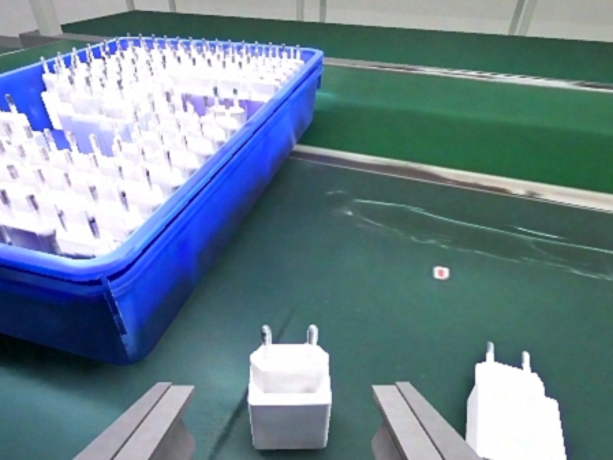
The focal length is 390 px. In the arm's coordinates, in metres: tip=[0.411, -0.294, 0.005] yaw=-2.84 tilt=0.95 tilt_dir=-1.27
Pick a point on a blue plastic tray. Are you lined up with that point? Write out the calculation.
Blue plastic tray: at (81, 270)
Going straight down, the gripper lands: below the picture
Gap right in the picture: about -0.096 m
Gap up in the picture: about 0.066 m
Picture right, in the arm's axes = (cos(yaw), sin(yaw)) = (cos(-2.84), sin(-2.84)) = (-0.955, -0.297)
Picture up, in the arm's axes = (-sin(yaw), cos(yaw)) = (0.297, -0.955)
Move = gap right * picture right + gap up * picture up = -0.096 * (-0.955, -0.297) + 0.066 * (0.297, -0.955) = (0.111, -0.035) m
Goal = tip + move = (0.411, -0.294) + (0.111, -0.035) = (0.522, -0.329) m
Length of the move = sqrt(0.111^2 + (-0.035)^2) = 0.116 m
Lined up (within 0.02 m)? 0.116 >= 0.02, so no
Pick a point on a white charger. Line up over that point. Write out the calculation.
White charger: at (275, 419)
Going straight down, the gripper lands: below the picture
Gap right in the picture: about -0.005 m
Gap up in the picture: about 0.024 m
Picture right, in the arm's axes = (cos(yaw), sin(yaw)) = (cos(-2.84), sin(-2.84)) = (-0.955, -0.297)
Picture up, in the arm's axes = (-sin(yaw), cos(yaw)) = (0.297, -0.955)
Move = gap right * picture right + gap up * picture up = -0.005 * (-0.955, -0.297) + 0.024 * (0.297, -0.955) = (0.012, -0.021) m
Goal = tip + move = (0.411, -0.294) + (0.012, -0.021) = (0.423, -0.315) m
Length of the move = sqrt(0.012^2 + (-0.021)^2) = 0.024 m
Lined up before moving (within 0.02 m)? 0.024 >= 0.02, so no
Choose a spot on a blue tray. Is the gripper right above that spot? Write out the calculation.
Blue tray: at (220, 210)
Going straight down, the gripper lands: below the picture
Gap right in the picture: about -0.054 m
Gap up in the picture: about 0.184 m
Picture right, in the arm's axes = (cos(yaw), sin(yaw)) = (cos(-2.84), sin(-2.84)) = (-0.955, -0.297)
Picture up, in the arm's axes = (-sin(yaw), cos(yaw)) = (0.297, -0.955)
Move = gap right * picture right + gap up * picture up = -0.054 * (-0.955, -0.297) + 0.184 * (0.297, -0.955) = (0.106, -0.160) m
Goal = tip + move = (0.411, -0.294) + (0.106, -0.160) = (0.517, -0.454) m
Length of the move = sqrt(0.106^2 + (-0.160)^2) = 0.192 m
Lined up (within 0.02 m)? 0.192 >= 0.02, so no
